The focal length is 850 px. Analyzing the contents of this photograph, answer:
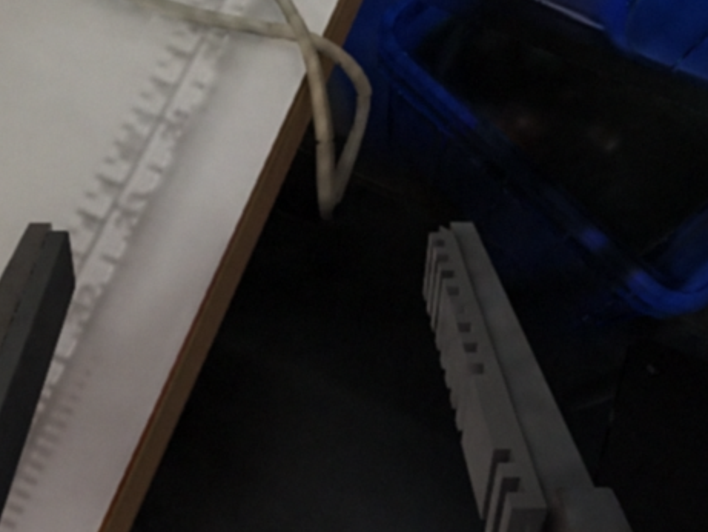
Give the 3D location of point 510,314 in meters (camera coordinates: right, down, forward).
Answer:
(0.021, 0.006, 0.122)

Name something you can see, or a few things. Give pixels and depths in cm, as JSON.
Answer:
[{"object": "grey cord", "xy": [298, 29], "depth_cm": 21.2}]

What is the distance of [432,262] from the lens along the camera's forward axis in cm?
13.6

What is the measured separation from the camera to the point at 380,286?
0.997 m

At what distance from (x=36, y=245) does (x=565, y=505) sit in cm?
8.3

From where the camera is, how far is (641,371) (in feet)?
2.142

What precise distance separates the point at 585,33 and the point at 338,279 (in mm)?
512

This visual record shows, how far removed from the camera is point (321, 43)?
0.216 meters

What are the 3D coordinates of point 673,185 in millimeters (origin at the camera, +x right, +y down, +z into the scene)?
(250, -68, 702)

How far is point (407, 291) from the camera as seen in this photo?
999mm

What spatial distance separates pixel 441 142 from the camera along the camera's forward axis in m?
0.774

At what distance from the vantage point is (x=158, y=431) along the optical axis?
20.4 centimetres

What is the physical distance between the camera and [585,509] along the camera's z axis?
0.300ft
